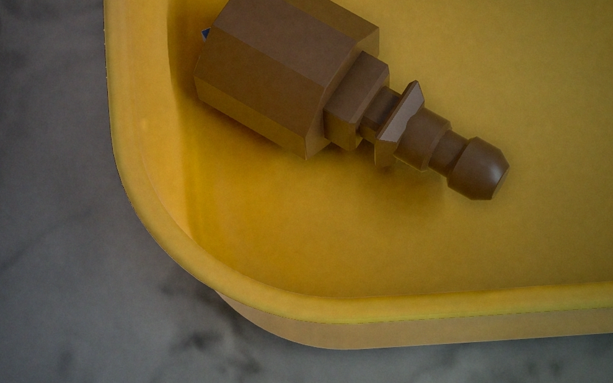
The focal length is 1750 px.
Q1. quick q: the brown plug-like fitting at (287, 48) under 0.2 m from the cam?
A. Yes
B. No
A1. B. No

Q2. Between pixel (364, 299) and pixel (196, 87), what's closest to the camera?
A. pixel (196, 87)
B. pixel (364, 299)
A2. B. pixel (364, 299)

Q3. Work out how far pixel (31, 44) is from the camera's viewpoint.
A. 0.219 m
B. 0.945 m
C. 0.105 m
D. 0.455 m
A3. D. 0.455 m

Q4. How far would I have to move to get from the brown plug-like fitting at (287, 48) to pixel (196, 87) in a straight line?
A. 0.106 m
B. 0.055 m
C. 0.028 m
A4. C. 0.028 m

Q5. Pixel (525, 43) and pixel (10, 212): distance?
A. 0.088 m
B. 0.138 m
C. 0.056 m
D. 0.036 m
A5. B. 0.138 m

